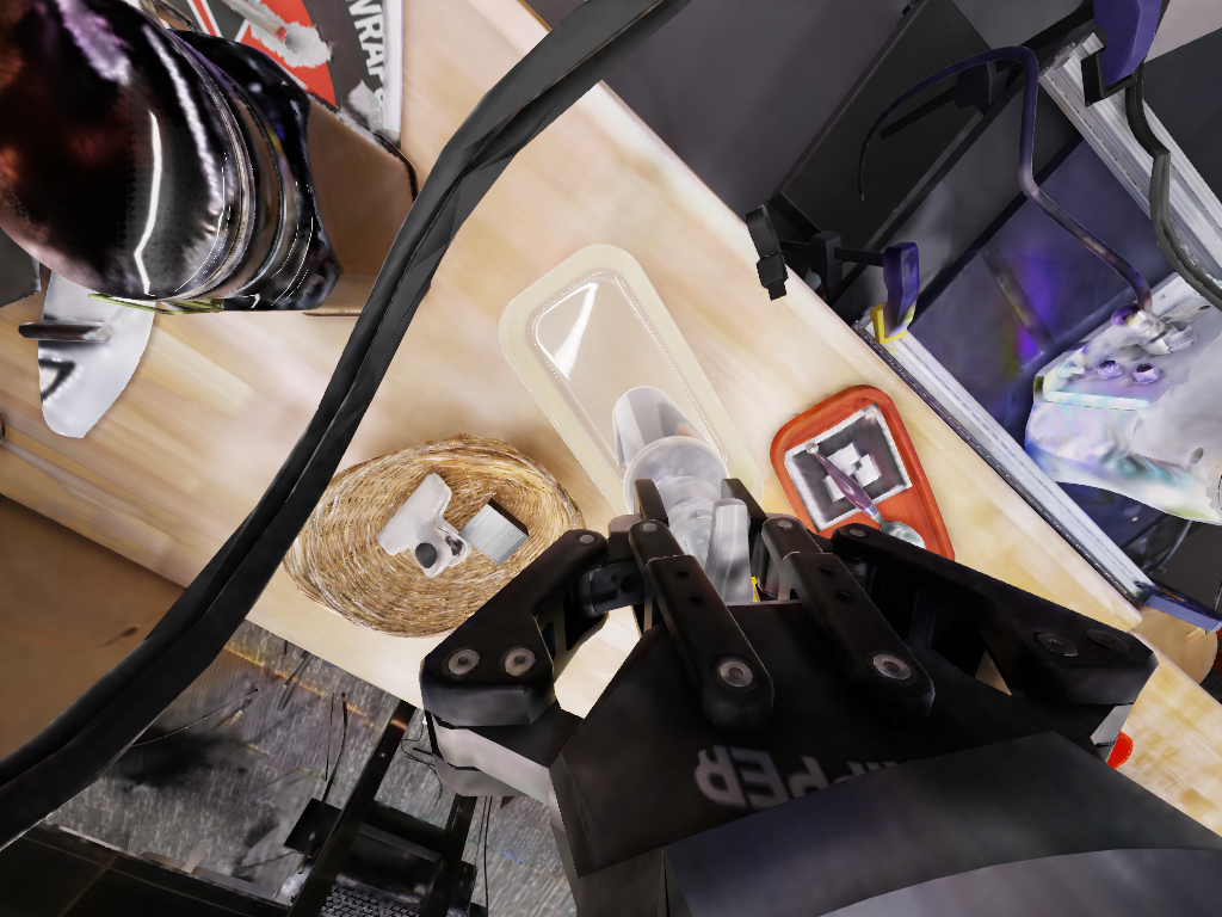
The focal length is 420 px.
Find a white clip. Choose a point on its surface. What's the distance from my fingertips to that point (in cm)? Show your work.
Where the fingertips would meet: pixel (686, 502), depth ≈ 16.9 cm
White clip: pixel (415, 516), depth ≈ 36.0 cm
Ahead = object depth − fingertip depth = 36.0 − 16.9 = 19.1 cm
Right of the fingertips ≈ -19.7 cm
Down from the fingertips ≈ 3.2 cm
Straight-line distance = √(ahead² + right² + down²) = √(19.1² + (-19.7)² + 3.2²) = 27.6 cm
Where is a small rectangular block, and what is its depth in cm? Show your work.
Location: (497, 528)
Opposite edges: (473, 515), (516, 550)
Apparent size = √((516 − 473)² + (550 − 515)²) = 55 px
True size ≈ 4.8 cm
Depth = focal length × true size / apparent size = 420 × 4.8 / 55 = 36.7 cm
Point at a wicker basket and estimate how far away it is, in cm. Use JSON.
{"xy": [479, 462], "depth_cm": 32.8}
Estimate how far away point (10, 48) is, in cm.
14.9
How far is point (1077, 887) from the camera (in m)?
0.026
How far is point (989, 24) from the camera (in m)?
1.074
